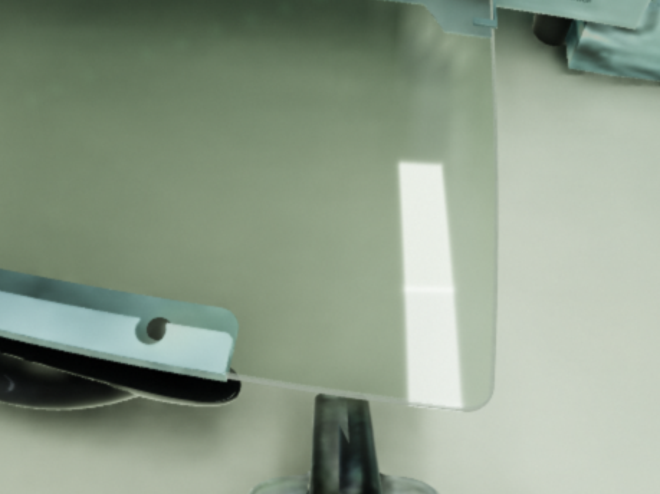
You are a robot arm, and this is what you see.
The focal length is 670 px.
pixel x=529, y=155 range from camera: 8.8 in.
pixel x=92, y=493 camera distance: 6.7 in.
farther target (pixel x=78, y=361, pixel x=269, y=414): Pixel x=269, y=414.
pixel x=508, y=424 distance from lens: 7.1 in.
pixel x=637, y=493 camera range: 6.7 in.
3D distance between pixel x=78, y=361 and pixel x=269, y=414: 2.3 in.
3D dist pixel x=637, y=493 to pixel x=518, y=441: 1.6 in.
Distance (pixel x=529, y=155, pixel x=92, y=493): 6.9 in.
